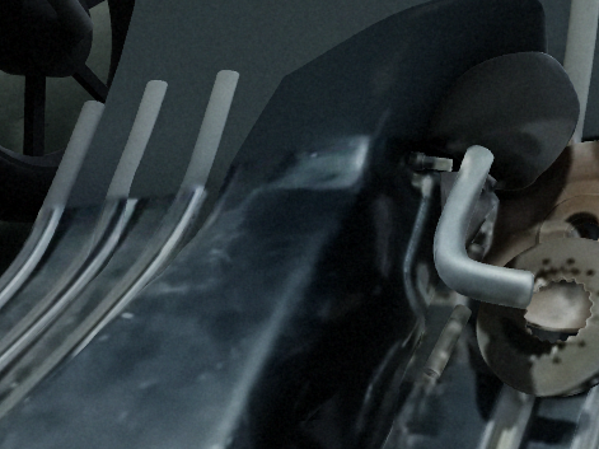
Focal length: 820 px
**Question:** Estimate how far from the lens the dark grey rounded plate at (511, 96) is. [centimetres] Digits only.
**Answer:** 44.4

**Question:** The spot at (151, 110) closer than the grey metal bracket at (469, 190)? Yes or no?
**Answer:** No

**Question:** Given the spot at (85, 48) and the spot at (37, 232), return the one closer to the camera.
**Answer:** spot at (37, 232)

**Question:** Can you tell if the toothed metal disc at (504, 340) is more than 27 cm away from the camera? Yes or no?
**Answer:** Yes

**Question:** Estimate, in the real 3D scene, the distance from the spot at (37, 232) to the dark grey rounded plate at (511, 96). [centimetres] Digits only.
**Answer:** 34.7

